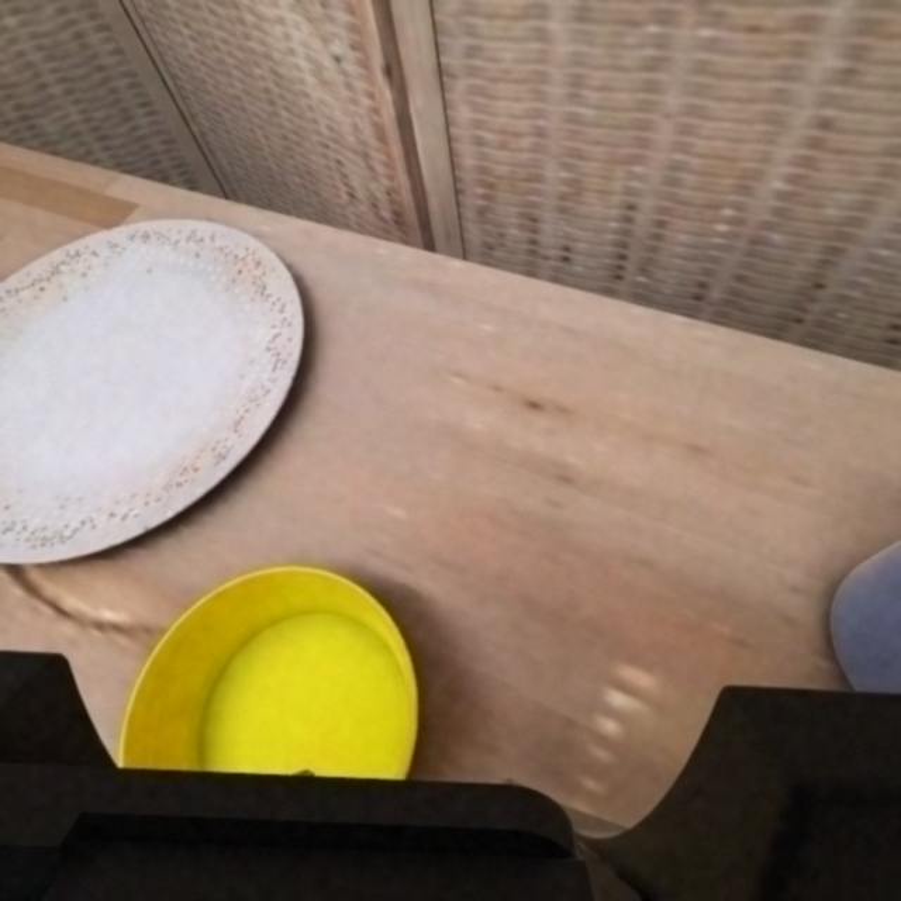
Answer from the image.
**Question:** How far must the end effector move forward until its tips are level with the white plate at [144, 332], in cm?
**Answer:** 27.5 cm forward.

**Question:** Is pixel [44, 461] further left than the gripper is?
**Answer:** yes

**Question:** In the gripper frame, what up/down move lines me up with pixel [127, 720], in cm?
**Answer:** The TCP, moving up or down in the gripper's own frame to center on pixel [127, 720], needs to go 4.1 cm down.

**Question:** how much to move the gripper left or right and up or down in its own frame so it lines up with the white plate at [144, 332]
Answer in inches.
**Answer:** Move the gripper 7.5 in left and 3.2 in up.

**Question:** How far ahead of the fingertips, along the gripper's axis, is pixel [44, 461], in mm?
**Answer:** About 210 mm, forward only.

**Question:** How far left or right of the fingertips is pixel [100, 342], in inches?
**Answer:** That's 8.7 in left.

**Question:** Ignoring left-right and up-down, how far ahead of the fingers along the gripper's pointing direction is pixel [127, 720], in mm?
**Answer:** Still 66 mm.

